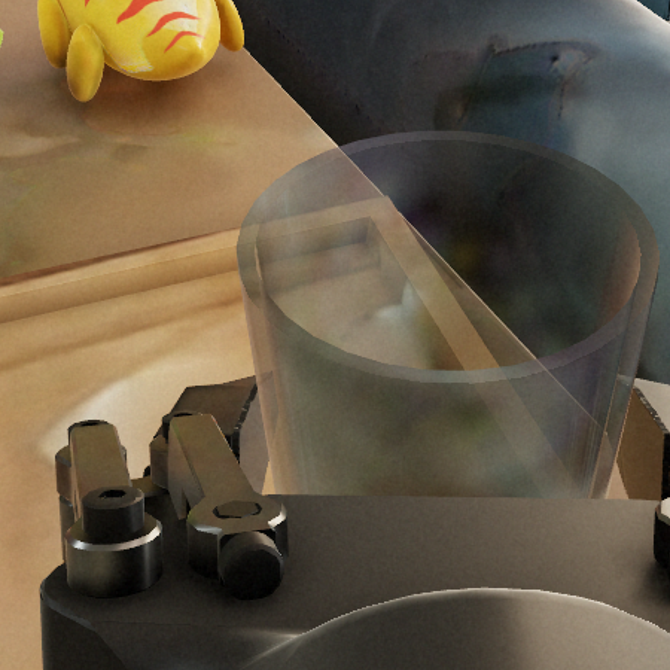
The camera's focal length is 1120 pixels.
### How far back from the lens is the drinking glass at [454, 355]?
1: 527 mm
2: 243 mm
2

### camera to the spot at pixel [241, 432] distance pls
1: 180 mm
2: 733 mm
3: 90 mm
4: 364 mm
1

### Please estimate how far the drinking glass at [454, 355] lies from the spot at pixel [270, 556].
1: 533 mm
2: 129 mm
3: 1083 mm
4: 262 mm
2

### How far off is the spot at pixel [133, 505] from the spot at pixel [40, 566]?
1: 45 mm
2: 212 mm
3: 98 mm
2

### how far away is the spot at pixel [46, 422] from the spot at pixel [241, 432]
1: 102 mm
2: 197 mm
3: 380 mm
2

### Tell me the distance from the viewpoint to the spot at pixel [91, 298].
1: 405 mm
2: 186 mm
1

### please estimate depth for the spot at pixel [270, 556]
1: 119 mm
2: 205 mm
3: 70 mm
1

